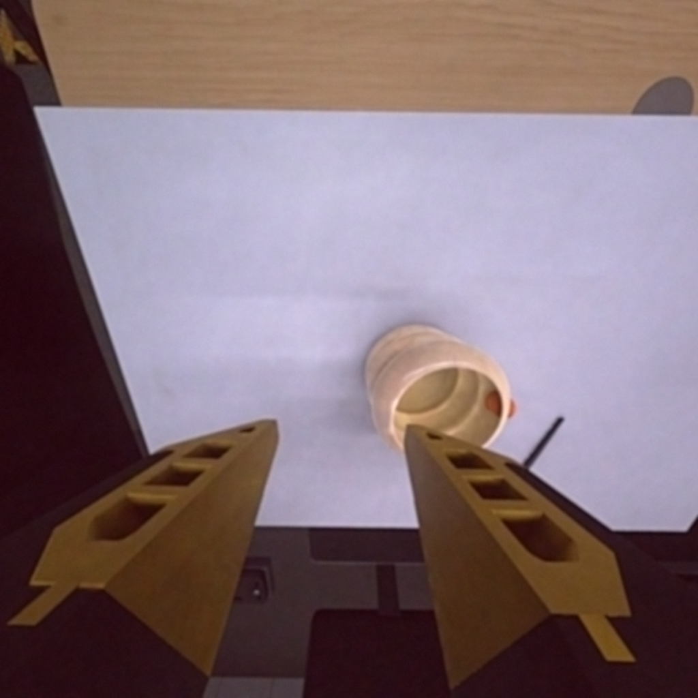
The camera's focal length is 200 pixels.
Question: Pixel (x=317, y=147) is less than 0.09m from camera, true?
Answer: nope

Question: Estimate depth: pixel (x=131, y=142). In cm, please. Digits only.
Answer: 17.7

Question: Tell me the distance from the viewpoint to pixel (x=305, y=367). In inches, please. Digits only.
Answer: 9.4

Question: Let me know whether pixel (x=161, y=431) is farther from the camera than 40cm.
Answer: nope

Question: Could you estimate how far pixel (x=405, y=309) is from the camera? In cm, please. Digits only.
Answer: 21.8

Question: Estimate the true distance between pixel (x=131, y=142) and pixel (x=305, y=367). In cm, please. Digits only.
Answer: 25.2

